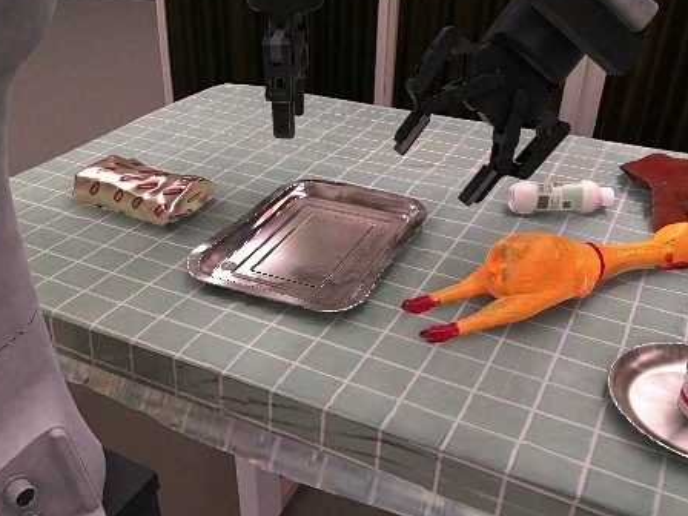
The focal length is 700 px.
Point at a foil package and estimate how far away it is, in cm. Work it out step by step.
Position in the image: (120, 191)
Edges: (77, 173), (201, 206)
Apparent size = sqrt((201 - 77)^2 + (206 - 173)^2) = 128 px
Real size ≈ 15.7 cm
Depth = focal length * real size / apparent size = 700 * 15.7 / 128 = 85.9 cm
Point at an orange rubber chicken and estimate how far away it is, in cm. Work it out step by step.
Position in the image: (525, 264)
Edges: (544, 233), (564, 299)
Apparent size = sqrt((564 - 544)^2 + (299 - 233)^2) = 69 px
Real size ≈ 6.3 cm
Depth = focal length * real size / apparent size = 700 * 6.3 / 69 = 63.9 cm
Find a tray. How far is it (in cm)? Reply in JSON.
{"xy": [307, 223], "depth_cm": 79.7}
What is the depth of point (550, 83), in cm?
57.9
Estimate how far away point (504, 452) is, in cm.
50.2
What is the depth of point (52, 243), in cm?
76.2
